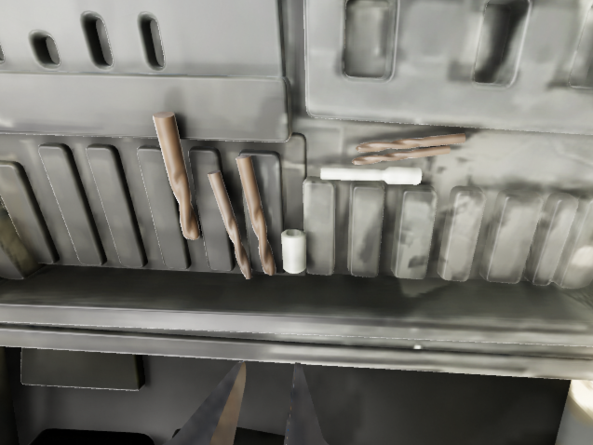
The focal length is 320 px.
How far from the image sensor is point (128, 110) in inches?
4.47

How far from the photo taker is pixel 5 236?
13.9cm

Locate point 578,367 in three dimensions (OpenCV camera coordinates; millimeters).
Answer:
(115, 59, 123)

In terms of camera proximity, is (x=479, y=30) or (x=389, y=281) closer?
(x=479, y=30)

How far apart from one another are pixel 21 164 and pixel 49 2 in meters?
0.06

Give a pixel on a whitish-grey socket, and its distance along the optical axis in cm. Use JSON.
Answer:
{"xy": [292, 250], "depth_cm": 12.8}

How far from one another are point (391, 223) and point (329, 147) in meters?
0.04

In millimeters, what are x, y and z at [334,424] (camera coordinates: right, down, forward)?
(21, 107, 167)

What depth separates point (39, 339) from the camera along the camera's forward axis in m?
0.13

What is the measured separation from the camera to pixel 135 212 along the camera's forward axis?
0.14 meters

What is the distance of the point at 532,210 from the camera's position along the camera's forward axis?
0.399 ft

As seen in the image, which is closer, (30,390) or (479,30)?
(479,30)

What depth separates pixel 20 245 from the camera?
0.14 metres

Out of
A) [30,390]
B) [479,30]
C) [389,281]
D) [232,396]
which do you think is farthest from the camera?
[30,390]

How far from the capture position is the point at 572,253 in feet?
0.42

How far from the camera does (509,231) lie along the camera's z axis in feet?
0.41

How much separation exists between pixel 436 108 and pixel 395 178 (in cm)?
2.7

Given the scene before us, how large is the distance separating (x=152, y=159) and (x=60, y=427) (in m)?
0.16
